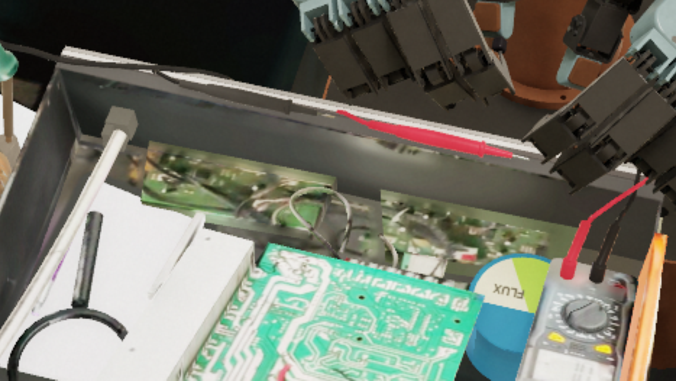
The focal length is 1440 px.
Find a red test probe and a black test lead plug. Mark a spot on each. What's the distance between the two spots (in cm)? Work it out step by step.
Red test probe: at (427, 139), depth ≈ 103.2 cm
Black test lead plug: at (600, 261), depth ≈ 97.7 cm
Difference across the image ≈ 14.2 cm
Depth difference = 103.2 − 97.7 = 5.5 cm
Straight-line distance = √(difference across the image² + depth difference²) = √(14.2² + 5.5²) = 15.2 cm
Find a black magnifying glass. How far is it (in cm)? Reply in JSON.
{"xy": [78, 306], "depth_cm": 103.1}
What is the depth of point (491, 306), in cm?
99.4
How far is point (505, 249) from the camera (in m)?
1.056
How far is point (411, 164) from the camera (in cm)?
105.7
